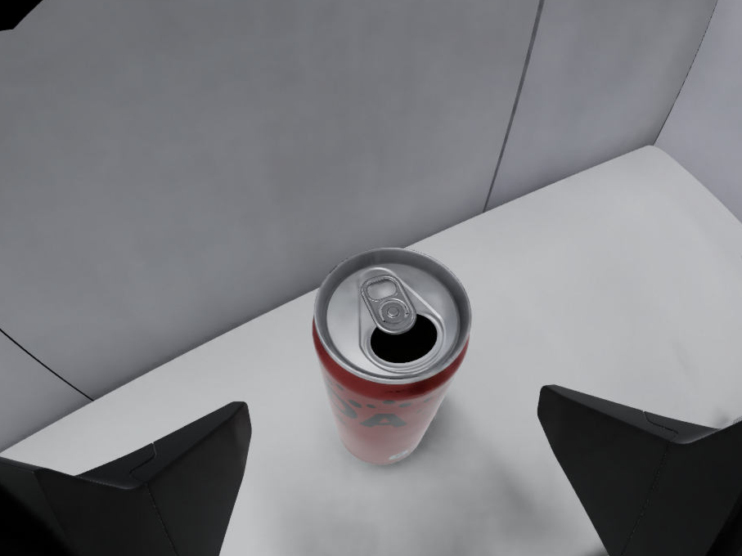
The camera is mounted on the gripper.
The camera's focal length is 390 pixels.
What's the lateral misalignment of the spot at pixel [430, 114] relative to the jaws? Give it in centimetres. Round it. Don't use digits. right by four centimetres
Which way and how far, horizontally and vertically, to line the fingers up with the red drink can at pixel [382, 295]? Give it in centimetres. Round it. Don't use digits. left by zero centimetres and up by three centimetres
What lateral offset separates the spot at pixel [268, 253] from the gripper's fingertips? Give it in centimetres. Round it. Don't use digits. left by seven centimetres
How far must I push the gripper forward so the fingertips line up with the red drink can? Give it in centimetres. Round it. Don't use digits. four centimetres
How far does the hand need to go straight ahead to be even with the spot at pixel [268, 253]? Give it in centimetres. Round it. Don't use digits. seventeen centimetres
Quick check: fingertips to the spot at pixel [430, 114], along the approach axis, how far? Give it in centimetres. Round it. Don't use digits. seventeen centimetres
